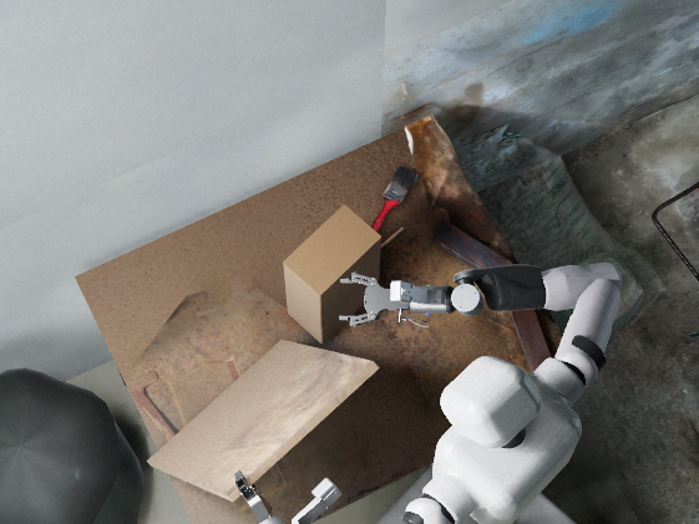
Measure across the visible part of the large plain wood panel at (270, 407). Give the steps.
Real span: about 42.3 cm
Edges: (188, 482), (333, 351)
Span in pixels = sqrt((333 - 188)^2 + (482 - 351)^2) = 195 px
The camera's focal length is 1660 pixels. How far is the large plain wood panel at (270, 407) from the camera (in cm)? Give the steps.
Depth = focal length * real span / span in pixels = 1660 * 42.3 / 195 = 360.1 cm
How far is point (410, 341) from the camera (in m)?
3.901
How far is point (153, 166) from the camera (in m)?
3.761
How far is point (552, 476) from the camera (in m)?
3.320
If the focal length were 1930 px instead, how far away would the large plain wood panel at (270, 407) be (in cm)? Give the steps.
Depth = focal length * real span / span in pixels = 1930 * 42.3 / 195 = 418.7 cm
